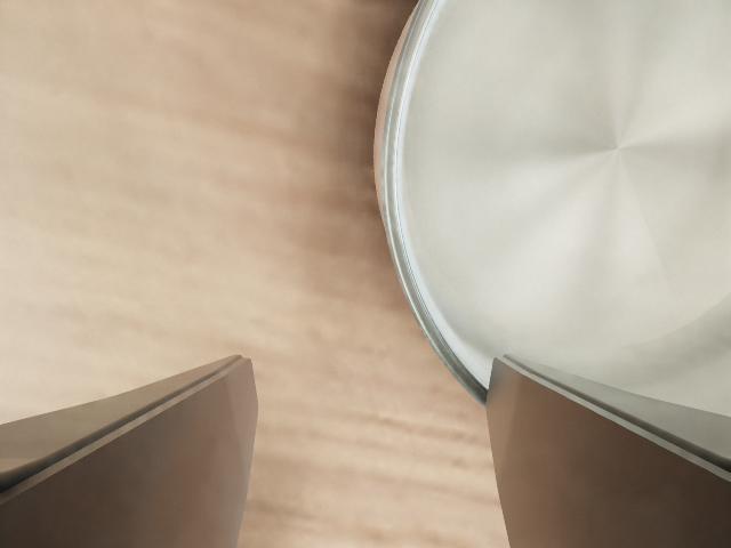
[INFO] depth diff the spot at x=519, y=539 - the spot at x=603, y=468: 1 in
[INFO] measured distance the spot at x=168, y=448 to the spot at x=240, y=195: 3 in
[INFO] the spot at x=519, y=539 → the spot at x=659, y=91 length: 3 in
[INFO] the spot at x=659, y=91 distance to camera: 5 in
